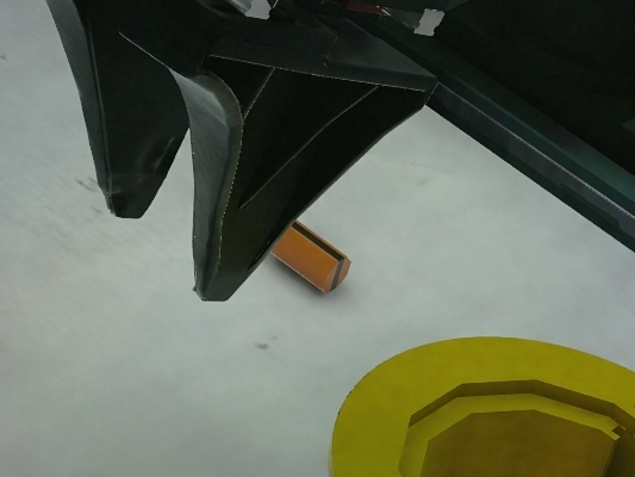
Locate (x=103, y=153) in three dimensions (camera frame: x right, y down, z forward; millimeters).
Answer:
(-54, -21, 708)

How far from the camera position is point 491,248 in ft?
3.047

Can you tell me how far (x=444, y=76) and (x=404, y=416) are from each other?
290 millimetres

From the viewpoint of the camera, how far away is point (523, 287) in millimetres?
916

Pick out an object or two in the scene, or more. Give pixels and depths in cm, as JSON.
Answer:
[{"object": "faceted cylinder", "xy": [305, 252], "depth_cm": 88.5}]

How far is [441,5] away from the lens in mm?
676

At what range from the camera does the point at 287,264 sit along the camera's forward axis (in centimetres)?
89.0

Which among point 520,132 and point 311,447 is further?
point 520,132

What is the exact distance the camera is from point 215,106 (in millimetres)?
635

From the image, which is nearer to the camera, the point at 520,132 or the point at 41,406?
the point at 41,406

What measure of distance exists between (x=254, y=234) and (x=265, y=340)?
0.165 meters

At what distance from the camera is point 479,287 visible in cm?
91.0

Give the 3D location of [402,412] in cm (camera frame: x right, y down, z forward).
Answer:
(2.2, 4.5, 74.0)

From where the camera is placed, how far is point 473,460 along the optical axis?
0.767 meters

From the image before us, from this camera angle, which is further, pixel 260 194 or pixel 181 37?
pixel 260 194

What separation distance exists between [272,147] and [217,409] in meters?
0.169

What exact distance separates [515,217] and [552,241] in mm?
15

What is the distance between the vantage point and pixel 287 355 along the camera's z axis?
861 millimetres
